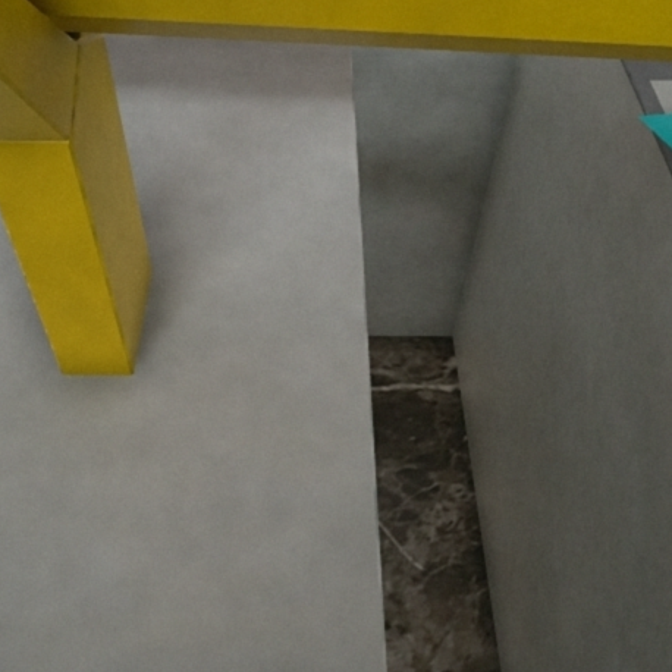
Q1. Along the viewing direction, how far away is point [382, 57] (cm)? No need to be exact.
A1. 28

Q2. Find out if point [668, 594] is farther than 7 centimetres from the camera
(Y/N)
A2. Y.

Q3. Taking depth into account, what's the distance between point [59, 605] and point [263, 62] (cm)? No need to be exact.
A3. 9

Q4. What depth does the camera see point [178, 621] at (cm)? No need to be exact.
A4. 7

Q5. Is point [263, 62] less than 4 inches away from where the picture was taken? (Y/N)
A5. N.

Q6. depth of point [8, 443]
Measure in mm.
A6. 82

